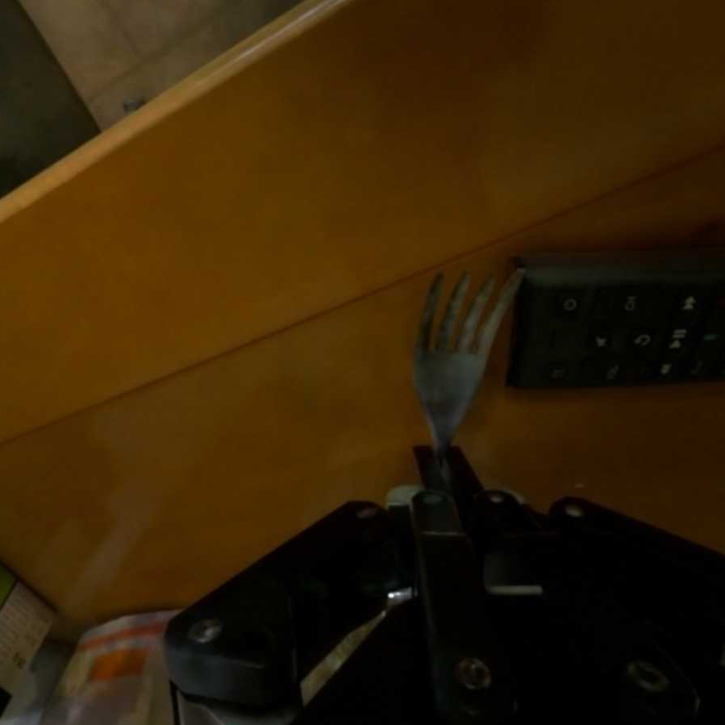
From where this photo was taken, how far away is the point at [497, 372]? Tell me briefly.
=> Somewhere near 19.5 cm.
The point at [276, 521] is it farther from camera than the point at [509, 309]?
=> yep
Check whether the distance from the camera to the metal utensil at [436, 383] exceeds 24 cm.
=> nope
Next: the point at [473, 314] or the point at [13, 263], which is closer to the camera? Answer in a sentence.
=> The point at [473, 314] is closer to the camera.
